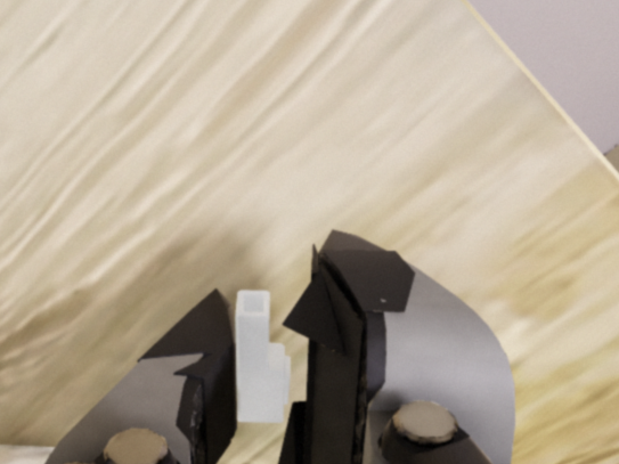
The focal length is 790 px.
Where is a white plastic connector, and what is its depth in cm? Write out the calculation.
Pixel: (261, 393)
Edges: (261, 290), (264, 422)
Apparent size = sqrt((264 - 261)^2 + (422 - 290)^2) = 132 px
Physical size: about 2.7 cm
Distance from the camera = focal length * physical size / apparent size = 790 * 2.7 / 132 = 16.2 cm
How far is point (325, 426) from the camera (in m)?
0.129
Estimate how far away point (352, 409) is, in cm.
11.6
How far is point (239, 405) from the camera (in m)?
0.153
